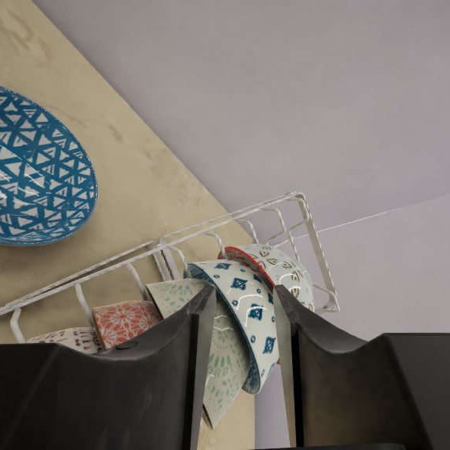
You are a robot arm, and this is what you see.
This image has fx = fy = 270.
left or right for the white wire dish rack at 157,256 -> Left, as far as I can tell.
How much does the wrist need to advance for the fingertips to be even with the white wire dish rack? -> Around 152 mm forward.
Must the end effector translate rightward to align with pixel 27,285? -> No.
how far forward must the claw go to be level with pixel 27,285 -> 51 mm from the fingertips.
